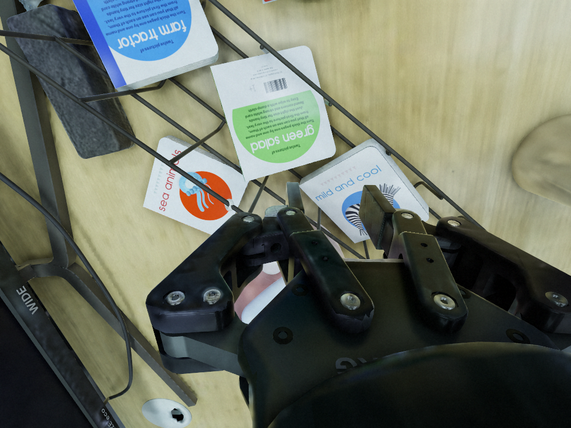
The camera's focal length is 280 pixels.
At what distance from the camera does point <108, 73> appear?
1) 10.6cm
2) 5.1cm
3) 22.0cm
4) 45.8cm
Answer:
3
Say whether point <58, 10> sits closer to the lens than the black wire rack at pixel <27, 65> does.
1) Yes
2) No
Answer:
2
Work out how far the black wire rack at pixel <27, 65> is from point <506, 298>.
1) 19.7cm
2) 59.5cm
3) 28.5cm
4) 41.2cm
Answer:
3
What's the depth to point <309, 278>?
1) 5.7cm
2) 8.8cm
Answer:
2
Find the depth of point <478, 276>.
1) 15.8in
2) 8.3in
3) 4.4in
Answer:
3
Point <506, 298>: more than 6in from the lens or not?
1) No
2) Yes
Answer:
1
